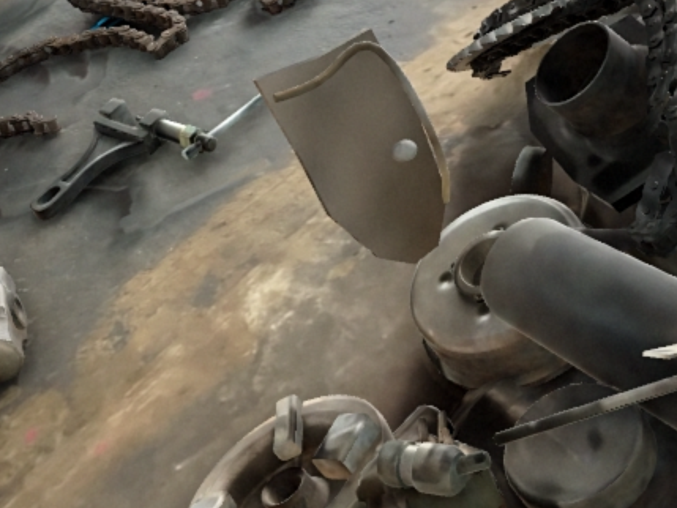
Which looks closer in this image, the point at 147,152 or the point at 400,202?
the point at 400,202

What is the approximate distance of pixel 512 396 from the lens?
60.7 cm

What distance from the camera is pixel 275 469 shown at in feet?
1.991

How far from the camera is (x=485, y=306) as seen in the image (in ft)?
2.009

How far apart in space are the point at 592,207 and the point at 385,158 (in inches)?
6.16

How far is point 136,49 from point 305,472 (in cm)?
55.6

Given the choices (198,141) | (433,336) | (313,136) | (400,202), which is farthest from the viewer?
(198,141)

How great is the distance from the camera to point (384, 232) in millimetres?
584

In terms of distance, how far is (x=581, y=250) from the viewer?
53.6cm

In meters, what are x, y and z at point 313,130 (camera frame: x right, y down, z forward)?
(-0.012, -0.057, 0.546)

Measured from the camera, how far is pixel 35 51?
1051 mm

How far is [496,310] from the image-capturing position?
1.843 ft

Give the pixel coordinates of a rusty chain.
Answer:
(144, 5)

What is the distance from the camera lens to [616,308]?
0.507m

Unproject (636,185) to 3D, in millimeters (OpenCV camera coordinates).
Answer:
(149, -34, 596)

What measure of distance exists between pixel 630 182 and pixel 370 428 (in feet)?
0.601

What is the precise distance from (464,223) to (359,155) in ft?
0.383
